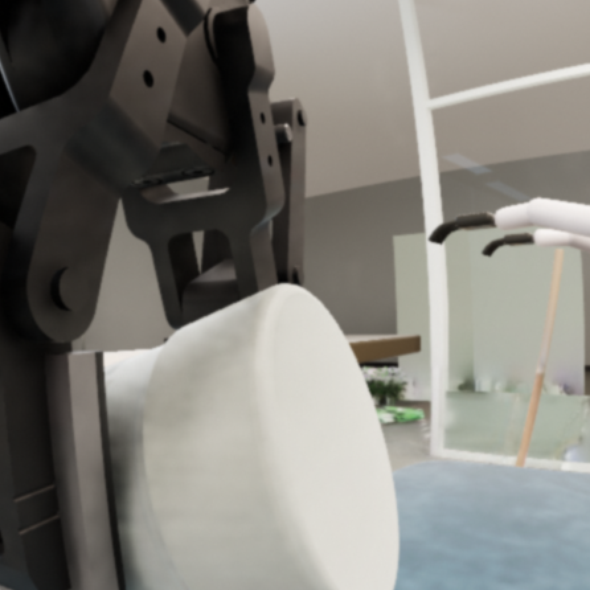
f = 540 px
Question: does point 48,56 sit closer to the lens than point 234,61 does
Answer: Yes.

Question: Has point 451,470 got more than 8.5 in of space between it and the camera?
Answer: Yes.

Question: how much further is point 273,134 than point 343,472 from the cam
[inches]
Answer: 1.5 in.

